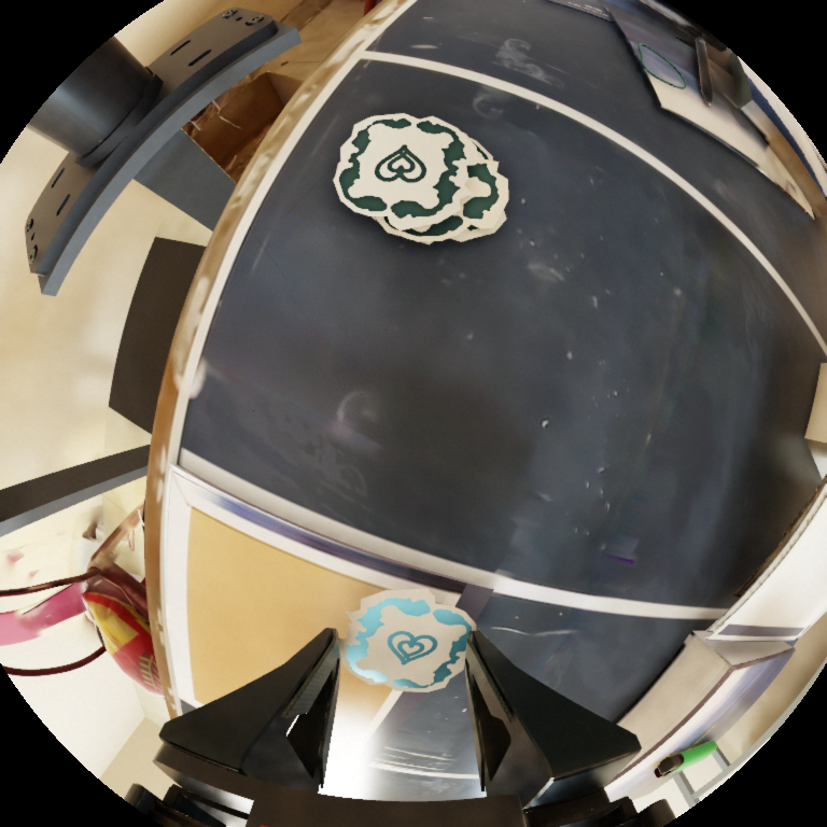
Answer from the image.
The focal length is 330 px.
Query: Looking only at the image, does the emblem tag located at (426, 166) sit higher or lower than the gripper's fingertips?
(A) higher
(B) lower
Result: (A)
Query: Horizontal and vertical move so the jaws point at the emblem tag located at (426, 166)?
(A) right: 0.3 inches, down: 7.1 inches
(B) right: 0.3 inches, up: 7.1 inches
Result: (B)
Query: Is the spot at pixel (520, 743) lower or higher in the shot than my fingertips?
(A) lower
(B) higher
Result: (A)
